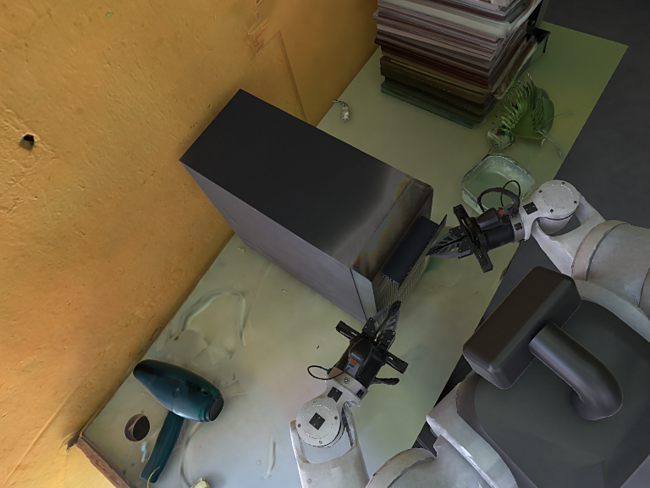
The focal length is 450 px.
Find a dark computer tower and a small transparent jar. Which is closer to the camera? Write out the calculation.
Dark computer tower: at (305, 225), depth ≈ 74.5 cm
Small transparent jar: at (496, 135), depth ≈ 113.2 cm
Compare the depths: 74.5 < 113.2
Answer: dark computer tower
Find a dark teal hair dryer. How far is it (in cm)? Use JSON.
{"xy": [180, 385], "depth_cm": 95.9}
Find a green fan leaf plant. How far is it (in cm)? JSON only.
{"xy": [531, 116], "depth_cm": 111.7}
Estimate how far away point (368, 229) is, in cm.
72.3
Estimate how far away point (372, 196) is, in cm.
74.4
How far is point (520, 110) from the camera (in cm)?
109.0
